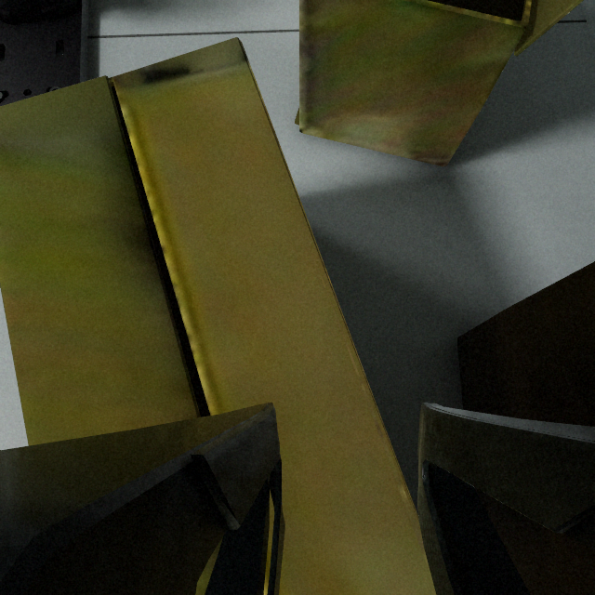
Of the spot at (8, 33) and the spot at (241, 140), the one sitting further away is the spot at (8, 33).
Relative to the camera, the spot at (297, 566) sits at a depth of 12.9 centimeters.
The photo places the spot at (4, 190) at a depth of 15.6 centimeters.
